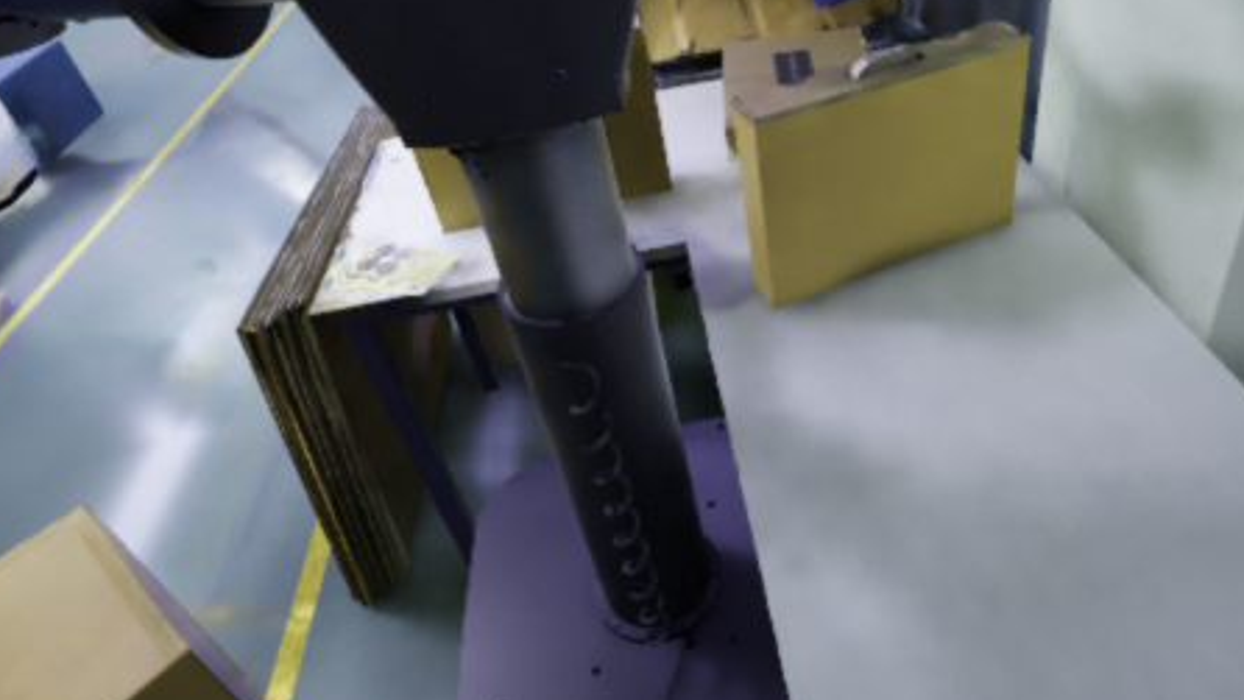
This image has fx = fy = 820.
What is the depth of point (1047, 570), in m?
0.812
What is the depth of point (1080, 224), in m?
1.258
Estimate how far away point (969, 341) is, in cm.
108.2
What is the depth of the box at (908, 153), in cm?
118.9
